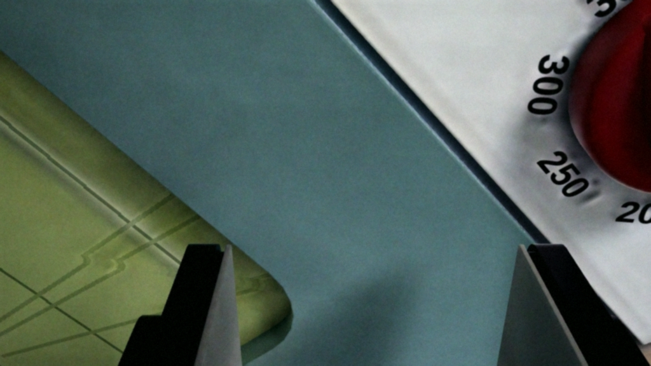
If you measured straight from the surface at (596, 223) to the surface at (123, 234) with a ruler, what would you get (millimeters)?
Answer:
113 millimeters
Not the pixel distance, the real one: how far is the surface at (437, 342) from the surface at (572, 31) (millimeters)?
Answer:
83 millimeters
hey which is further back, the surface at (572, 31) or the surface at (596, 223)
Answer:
the surface at (596, 223)
